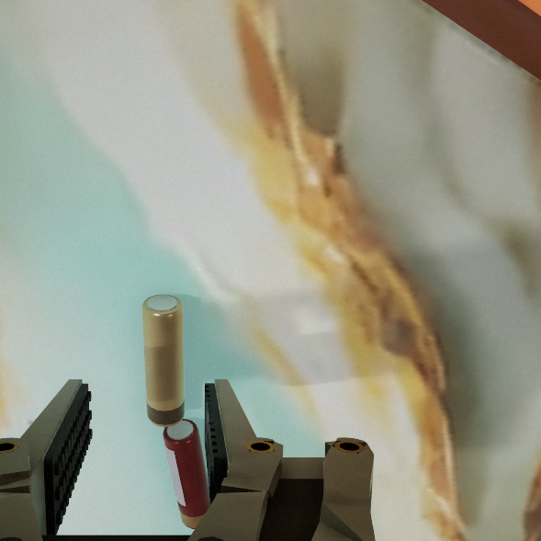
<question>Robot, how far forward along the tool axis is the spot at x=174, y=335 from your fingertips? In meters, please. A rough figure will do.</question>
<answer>0.02 m</answer>
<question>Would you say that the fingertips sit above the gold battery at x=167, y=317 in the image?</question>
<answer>No</answer>
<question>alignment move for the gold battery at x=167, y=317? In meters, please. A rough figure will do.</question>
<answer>Right: 0.01 m; up: 0.03 m</answer>
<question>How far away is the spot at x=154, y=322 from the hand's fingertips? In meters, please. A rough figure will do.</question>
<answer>0.03 m</answer>
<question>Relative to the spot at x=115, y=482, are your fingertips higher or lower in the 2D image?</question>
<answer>Higher</answer>
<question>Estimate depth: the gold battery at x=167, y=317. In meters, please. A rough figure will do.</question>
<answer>0.20 m</answer>
